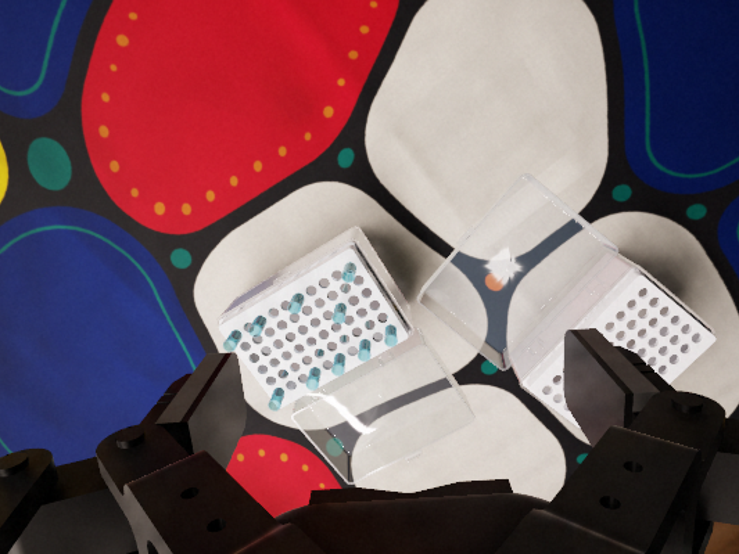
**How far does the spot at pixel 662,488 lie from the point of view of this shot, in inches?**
2.8 inches

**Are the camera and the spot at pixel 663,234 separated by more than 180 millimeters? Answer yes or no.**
yes

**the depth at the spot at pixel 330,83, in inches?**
15.6 inches

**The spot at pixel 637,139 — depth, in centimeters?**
40.0 centimeters

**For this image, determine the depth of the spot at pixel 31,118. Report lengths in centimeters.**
40.9 centimeters

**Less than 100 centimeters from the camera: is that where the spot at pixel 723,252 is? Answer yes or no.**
yes

